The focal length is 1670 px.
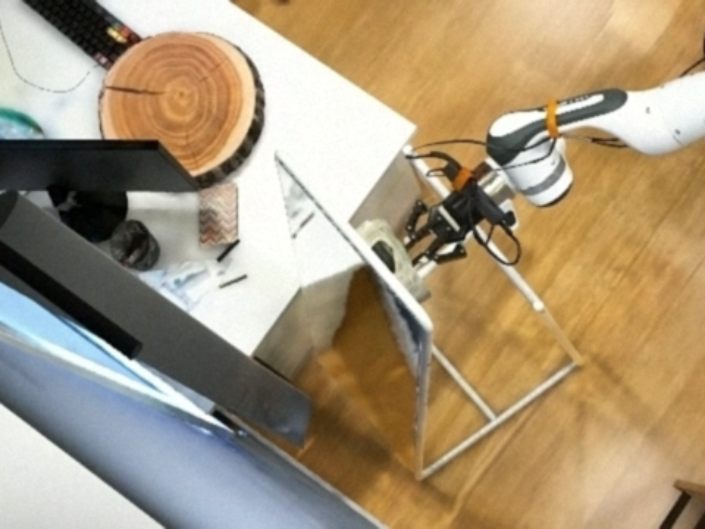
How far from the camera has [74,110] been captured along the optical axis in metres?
3.670

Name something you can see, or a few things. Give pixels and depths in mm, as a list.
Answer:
- mesh pen cup (143, 265): 3502 mm
- white-framed rack (375, 346): 3161 mm

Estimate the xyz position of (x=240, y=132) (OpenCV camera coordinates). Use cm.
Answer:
(-23.8, -27.8, 353.8)

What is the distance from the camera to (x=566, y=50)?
430.1 centimetres

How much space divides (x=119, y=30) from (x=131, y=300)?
1.624 meters

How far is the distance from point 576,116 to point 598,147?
1444 mm

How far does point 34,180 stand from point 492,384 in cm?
132.3

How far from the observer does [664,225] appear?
4176mm

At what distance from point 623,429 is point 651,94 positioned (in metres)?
1.473

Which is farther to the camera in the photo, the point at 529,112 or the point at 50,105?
the point at 50,105

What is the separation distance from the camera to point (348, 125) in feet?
11.726

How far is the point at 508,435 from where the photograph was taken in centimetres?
412.9

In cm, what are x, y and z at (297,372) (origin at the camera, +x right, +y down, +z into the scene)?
(-13.9, 27.2, 421.3)

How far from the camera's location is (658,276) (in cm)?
415.3

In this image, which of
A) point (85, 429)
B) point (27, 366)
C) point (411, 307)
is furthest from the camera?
point (411, 307)

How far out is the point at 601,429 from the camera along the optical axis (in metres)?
4.100

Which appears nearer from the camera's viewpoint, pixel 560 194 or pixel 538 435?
pixel 560 194

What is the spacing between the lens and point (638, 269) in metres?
4.164
